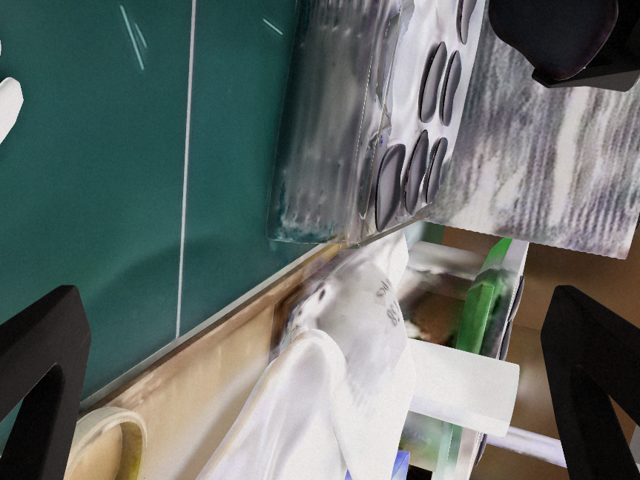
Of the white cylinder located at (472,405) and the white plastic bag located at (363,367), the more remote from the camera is the white cylinder.
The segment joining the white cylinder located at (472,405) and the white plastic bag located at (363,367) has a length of 31 centimetres.
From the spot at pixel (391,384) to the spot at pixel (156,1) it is 44 centimetres.
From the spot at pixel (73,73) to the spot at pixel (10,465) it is 24 centimetres.
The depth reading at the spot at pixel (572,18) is 38 centimetres.
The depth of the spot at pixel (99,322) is 36 centimetres.
